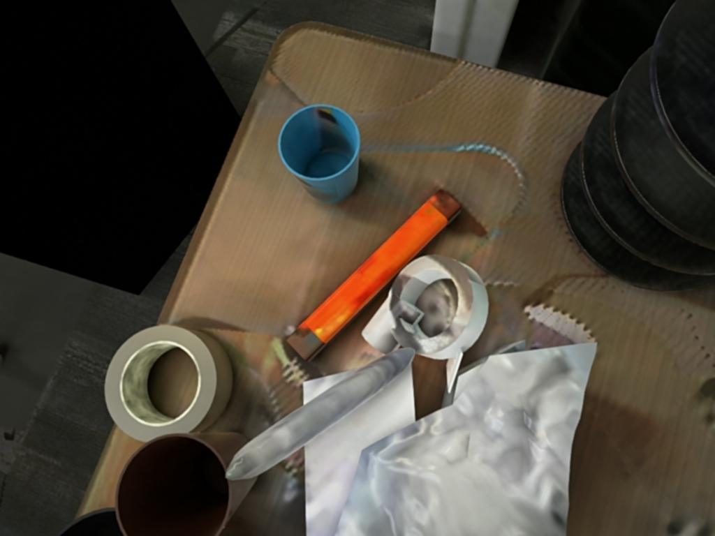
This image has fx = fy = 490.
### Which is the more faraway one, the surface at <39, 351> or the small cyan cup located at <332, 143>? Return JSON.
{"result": "surface at <39, 351>"}

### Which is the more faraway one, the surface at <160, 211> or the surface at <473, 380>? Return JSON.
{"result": "surface at <160, 211>"}

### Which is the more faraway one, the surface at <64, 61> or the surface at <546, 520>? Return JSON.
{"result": "surface at <64, 61>"}

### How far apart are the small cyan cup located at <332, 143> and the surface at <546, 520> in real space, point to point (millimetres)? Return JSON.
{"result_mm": 402}

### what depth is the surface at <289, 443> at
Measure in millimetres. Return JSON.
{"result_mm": 363}

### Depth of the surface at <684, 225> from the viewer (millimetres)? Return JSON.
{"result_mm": 369}

